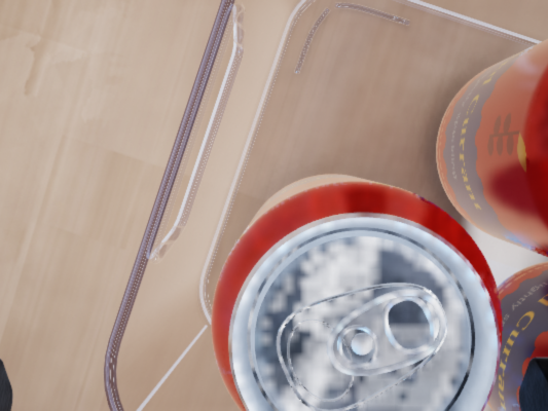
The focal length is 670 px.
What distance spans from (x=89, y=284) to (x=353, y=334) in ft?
0.507

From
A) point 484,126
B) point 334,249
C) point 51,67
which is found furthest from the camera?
point 51,67

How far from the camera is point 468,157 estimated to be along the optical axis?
198mm

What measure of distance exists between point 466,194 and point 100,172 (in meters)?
0.138

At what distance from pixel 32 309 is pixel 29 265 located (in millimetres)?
18

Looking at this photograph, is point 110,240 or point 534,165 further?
point 110,240

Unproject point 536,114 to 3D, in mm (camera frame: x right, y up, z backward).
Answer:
(57, 20, -147)

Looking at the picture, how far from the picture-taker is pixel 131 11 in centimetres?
25.8

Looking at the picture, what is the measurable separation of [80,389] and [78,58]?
132 mm

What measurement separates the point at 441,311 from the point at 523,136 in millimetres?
45

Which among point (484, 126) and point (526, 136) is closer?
point (526, 136)

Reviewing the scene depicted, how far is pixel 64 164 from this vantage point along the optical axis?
0.263 m

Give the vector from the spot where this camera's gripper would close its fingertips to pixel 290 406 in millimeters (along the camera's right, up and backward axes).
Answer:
(5, -15, -35)

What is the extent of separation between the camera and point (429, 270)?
0.454 ft

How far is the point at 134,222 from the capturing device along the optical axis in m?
0.264

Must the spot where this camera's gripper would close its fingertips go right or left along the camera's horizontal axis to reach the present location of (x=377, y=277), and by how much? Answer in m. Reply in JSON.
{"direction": "right", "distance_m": 0.023}

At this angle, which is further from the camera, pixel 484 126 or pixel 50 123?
pixel 50 123

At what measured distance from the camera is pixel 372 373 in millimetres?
138

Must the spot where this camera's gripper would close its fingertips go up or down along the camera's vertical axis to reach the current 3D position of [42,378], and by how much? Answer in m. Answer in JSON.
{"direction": "down", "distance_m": 0.042}

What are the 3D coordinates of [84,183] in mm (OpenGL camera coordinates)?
(-74, 9, -263)

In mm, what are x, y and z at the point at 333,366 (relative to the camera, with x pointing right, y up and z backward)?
(12, -33, -140)

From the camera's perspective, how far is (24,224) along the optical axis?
0.869 feet

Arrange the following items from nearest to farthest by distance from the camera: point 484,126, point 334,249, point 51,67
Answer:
point 334,249 → point 484,126 → point 51,67

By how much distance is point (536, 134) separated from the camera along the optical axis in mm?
147

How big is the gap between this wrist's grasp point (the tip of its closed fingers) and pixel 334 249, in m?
0.040

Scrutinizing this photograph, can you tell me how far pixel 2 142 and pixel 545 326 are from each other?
0.205 metres

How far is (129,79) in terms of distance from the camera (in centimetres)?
26.0
